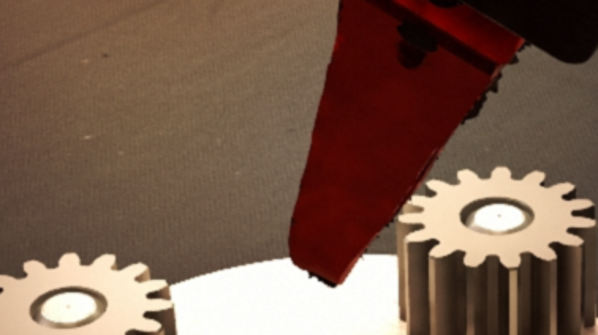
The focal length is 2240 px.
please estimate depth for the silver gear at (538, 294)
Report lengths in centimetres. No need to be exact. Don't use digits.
forty-six centimetres
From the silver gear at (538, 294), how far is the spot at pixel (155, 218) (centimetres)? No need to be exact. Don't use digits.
twelve centimetres
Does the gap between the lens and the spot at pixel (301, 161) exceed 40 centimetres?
yes
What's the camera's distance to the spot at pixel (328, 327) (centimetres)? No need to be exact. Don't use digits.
forty-eight centimetres
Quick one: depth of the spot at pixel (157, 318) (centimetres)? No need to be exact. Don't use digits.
forty-five centimetres
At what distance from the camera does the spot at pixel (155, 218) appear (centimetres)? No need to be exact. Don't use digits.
fifty-four centimetres
